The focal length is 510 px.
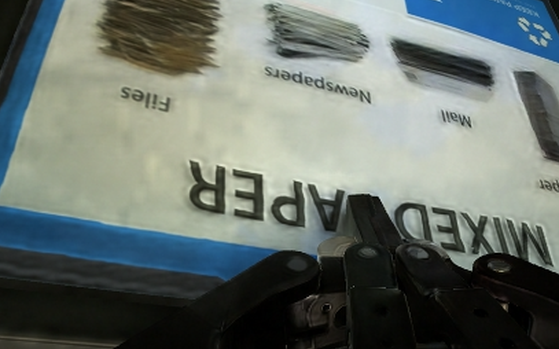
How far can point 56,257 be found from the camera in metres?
0.14

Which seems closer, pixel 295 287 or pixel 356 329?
pixel 356 329

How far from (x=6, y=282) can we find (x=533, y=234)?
0.19m

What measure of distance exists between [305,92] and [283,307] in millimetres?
113

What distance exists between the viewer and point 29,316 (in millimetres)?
130

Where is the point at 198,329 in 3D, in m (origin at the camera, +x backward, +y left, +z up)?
(-0.097, 0.015, -0.029)

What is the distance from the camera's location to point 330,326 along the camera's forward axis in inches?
4.89

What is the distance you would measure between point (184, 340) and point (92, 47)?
0.12 meters

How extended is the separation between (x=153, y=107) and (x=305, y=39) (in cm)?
8.3

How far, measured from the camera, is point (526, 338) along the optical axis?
0.09 meters

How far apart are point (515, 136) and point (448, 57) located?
0.05 m

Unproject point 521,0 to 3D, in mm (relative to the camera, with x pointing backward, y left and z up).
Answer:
(-324, -155, 111)

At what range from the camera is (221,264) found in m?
0.15

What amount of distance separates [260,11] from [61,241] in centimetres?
13.4

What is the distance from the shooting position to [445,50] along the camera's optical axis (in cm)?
26.1

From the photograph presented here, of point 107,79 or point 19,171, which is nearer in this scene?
point 19,171

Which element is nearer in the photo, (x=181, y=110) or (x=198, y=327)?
(x=198, y=327)

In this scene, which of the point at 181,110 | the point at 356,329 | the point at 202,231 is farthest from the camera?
the point at 181,110

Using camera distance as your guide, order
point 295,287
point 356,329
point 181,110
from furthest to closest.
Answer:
1. point 181,110
2. point 295,287
3. point 356,329

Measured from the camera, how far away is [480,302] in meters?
0.10

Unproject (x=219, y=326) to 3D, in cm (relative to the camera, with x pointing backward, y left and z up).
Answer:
(-9.8, 1.2, -2.9)

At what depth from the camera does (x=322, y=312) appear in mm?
122

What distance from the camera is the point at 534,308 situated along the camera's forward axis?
0.11 m
